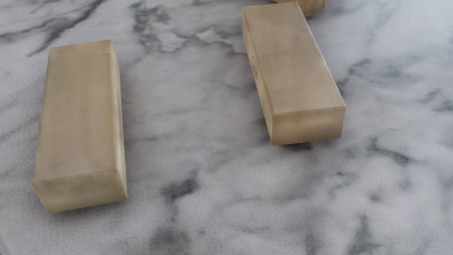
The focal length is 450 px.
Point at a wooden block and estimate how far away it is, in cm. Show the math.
Location: (87, 106)
Edge pixels: (39, 128), (122, 123)
Size in pixels = sqrt((122 - 39)^2 + (128 - 123)^2) = 83 px
Actual size: about 2.6 cm
Depth = focal length * actual size / size in pixels = 450 * 2.6 / 83 = 14.1 cm
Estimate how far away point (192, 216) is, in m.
0.14
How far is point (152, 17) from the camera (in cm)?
22.1
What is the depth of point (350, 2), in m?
0.23
